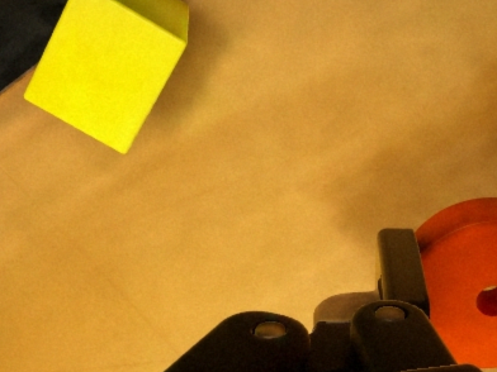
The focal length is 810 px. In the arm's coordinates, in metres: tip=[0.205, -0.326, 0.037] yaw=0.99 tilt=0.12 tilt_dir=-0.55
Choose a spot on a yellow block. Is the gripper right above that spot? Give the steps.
Yellow block: pixel (127, 23)
Where the gripper would land: (443, 142)
Offset right in the image ≈ -0.082 m
Offset up in the image ≈ 0.041 m
Image right, in the arm's axes = (cos(yaw), sin(yaw)) = (cos(0.99), sin(0.99)) = (0.549, 0.836)
Image up, in the arm's axes = (-sin(yaw), cos(yaw)) = (-0.836, 0.549)
Move = offset right × image right + offset up × image up = -0.082 × (0.549, 0.836) + 0.041 × (-0.836, 0.549) = (-0.079, -0.046) m
Goal = tip + move = (0.205, -0.326) + (-0.079, -0.046) = (0.126, -0.372) m
Length of the move = √((-0.079)² + (-0.046)²) = 0.091 m
Lined up (within 0.02 m)? 0.091 ≥ 0.02, so no
